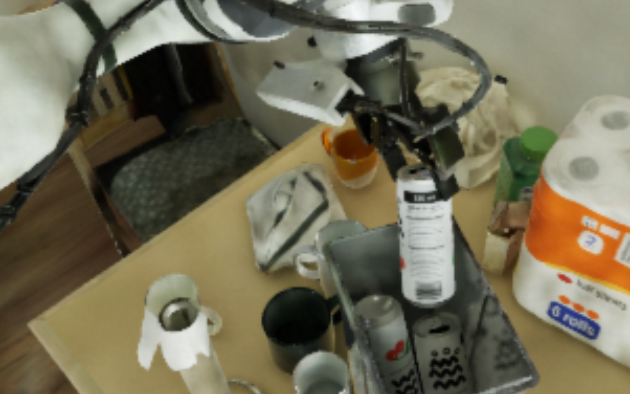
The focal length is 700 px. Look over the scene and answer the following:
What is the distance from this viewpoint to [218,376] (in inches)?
35.09

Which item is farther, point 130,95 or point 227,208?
point 130,95

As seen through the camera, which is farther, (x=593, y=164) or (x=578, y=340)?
(x=578, y=340)

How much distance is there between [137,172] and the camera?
1.764 meters

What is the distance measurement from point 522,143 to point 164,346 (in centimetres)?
61.1

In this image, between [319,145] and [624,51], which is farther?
[319,145]

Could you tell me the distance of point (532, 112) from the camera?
130.8 centimetres

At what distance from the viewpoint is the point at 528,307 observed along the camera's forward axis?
107.2cm

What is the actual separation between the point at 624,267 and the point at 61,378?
1.575m

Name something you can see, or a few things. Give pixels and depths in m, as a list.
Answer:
- black mug (285, 327): 1.096 m
- white can (419, 256): 0.725 m
- small white mug (325, 388): 1.024 m
- cardboard tube roll (197, 353): 0.806 m

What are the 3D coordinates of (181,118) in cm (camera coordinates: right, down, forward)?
(-34.5, -20.4, 183.7)

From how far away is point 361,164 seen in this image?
1.205 m

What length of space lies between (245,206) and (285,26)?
0.753m

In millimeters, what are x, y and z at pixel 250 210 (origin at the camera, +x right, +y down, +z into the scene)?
(-113, 24, 1240)

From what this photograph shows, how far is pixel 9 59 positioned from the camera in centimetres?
43.6

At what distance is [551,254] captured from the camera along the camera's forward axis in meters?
0.955

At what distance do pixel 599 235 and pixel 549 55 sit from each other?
44.3 cm

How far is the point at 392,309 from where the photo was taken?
759 mm
